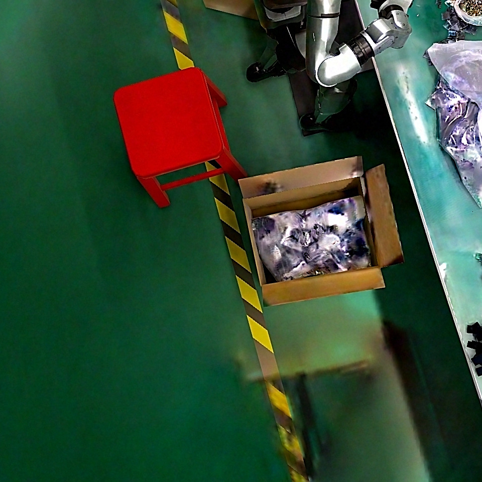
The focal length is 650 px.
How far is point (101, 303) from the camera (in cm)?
233.2
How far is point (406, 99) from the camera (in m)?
1.612
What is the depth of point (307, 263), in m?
2.210
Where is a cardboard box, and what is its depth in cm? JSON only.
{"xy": [384, 231], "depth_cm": 201.7}
